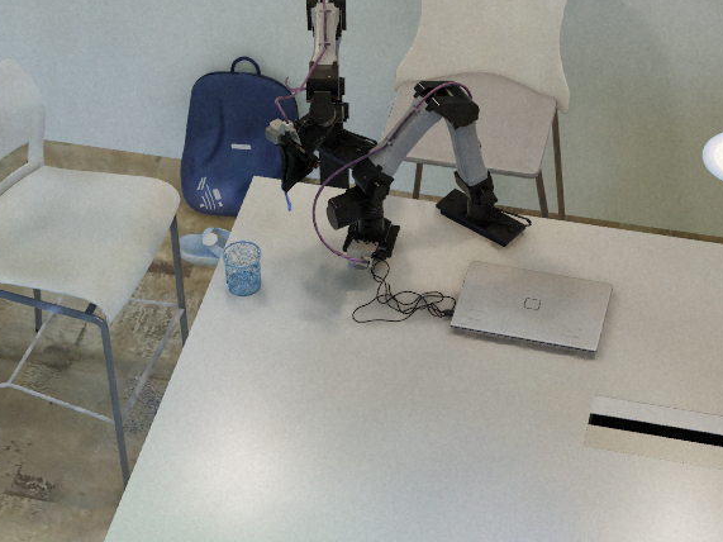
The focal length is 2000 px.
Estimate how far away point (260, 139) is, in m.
6.218
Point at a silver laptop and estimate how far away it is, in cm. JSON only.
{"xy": [514, 298], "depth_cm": 448.3}
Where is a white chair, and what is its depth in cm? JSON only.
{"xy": [8, 241], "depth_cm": 524.3}
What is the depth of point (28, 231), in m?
5.270
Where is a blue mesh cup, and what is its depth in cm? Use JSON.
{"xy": [250, 280], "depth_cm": 452.3}
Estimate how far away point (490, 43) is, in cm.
557.4
